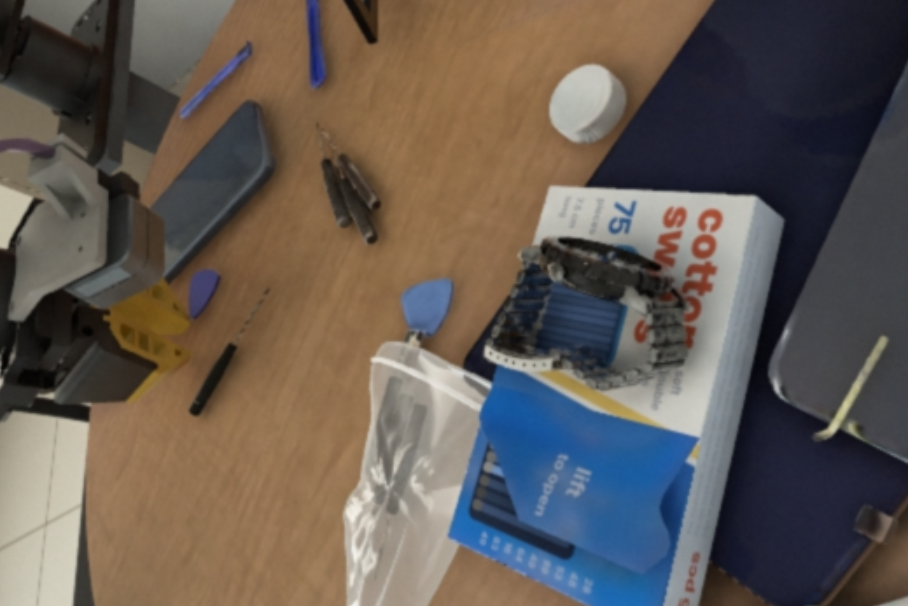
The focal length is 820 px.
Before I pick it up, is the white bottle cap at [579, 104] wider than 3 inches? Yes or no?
No

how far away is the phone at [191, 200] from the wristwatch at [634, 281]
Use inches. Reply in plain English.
approx 14.7 inches

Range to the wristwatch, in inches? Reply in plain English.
Approximately 9.2 inches.

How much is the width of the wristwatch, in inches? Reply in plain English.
I'd say 2.3 inches.

